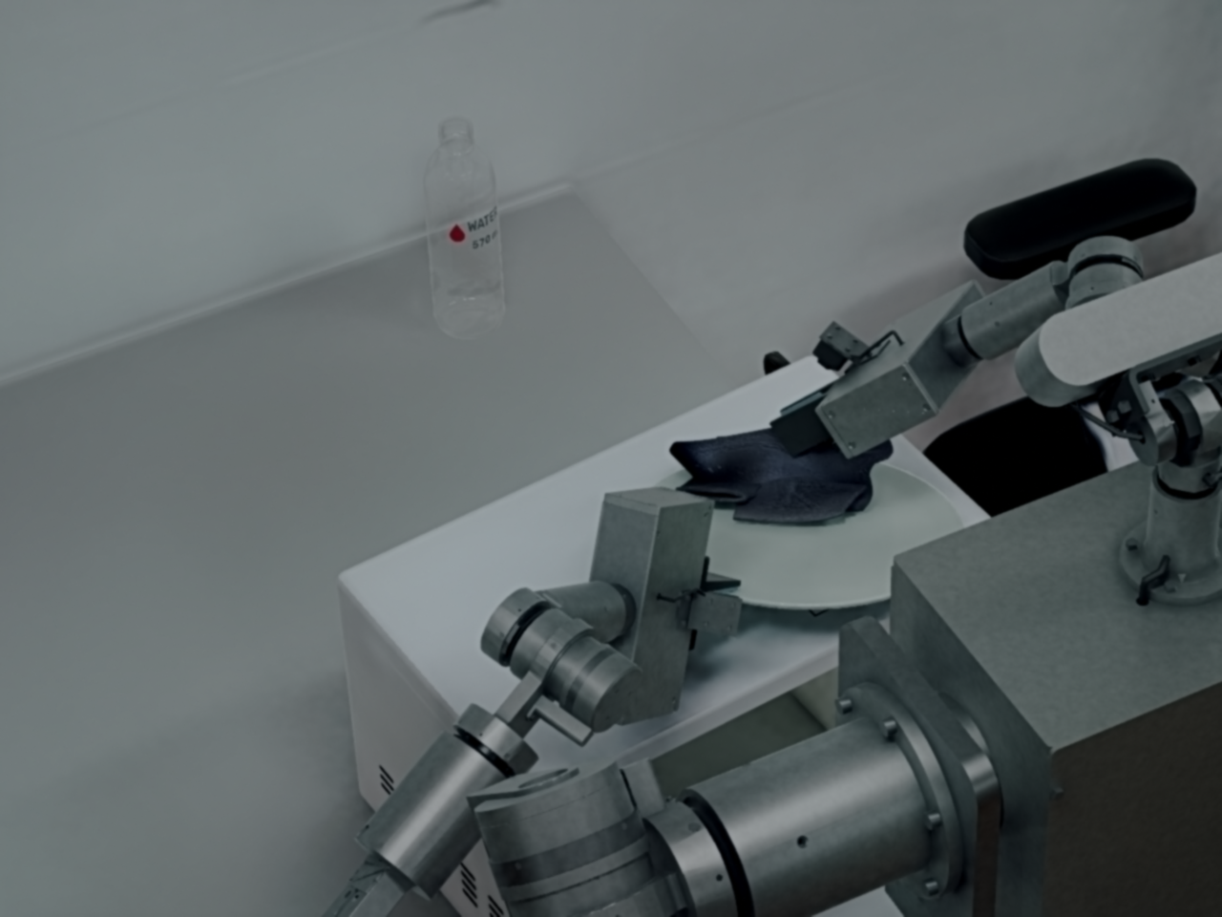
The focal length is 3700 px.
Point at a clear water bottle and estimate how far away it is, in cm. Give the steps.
Pixel: (472, 181)
Endpoints: (427, 242), (500, 236)
Size in pixels = √((500 − 427)² + (242 − 236)²) = 73 px
Real size ≈ 6.4 cm
Distance = focal length × real size / size in pixels = 3700 × 6.4 / 73 = 324.4 cm
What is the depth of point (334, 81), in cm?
328.5
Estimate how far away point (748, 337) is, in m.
3.736
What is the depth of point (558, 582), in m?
2.729
